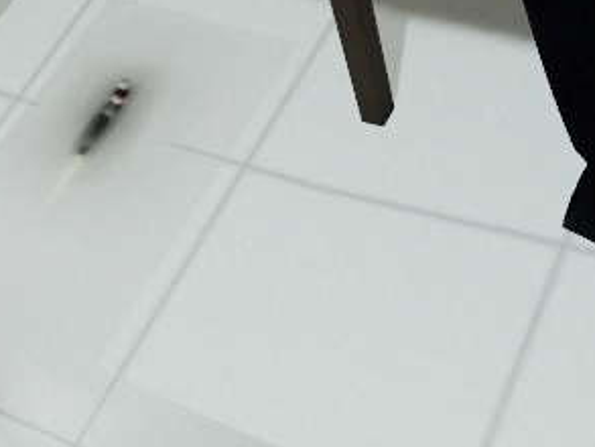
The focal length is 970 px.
- how far between pixel 378,124 and pixel 336,13
[A] 0.5 meters
[B] 0.2 meters
- B
- How far back from the lens is pixel 338,1?
[A] 1.1 meters
[B] 2.9 meters
[C] 0.7 meters
[D] 1.8 meters
- A
- How far do you reckon pixel 338,1 is from pixel 382,98?
[A] 0.4 meters
[B] 0.2 meters
- B
- depth from camera for pixel 382,98
[A] 0.7 meters
[B] 0.4 meters
[C] 1.3 meters
[D] 0.2 meters
- C
- How far back from the lens is pixel 380,88?
[A] 0.9 meters
[B] 0.6 meters
[C] 1.3 meters
- C
- Depth estimate for pixel 378,124, please.
[A] 1.3 meters
[B] 2.6 meters
[C] 5.1 meters
[D] 0.7 meters
- A
- please estimate depth for pixel 368,59
[A] 1.2 meters
[B] 2.2 meters
- A
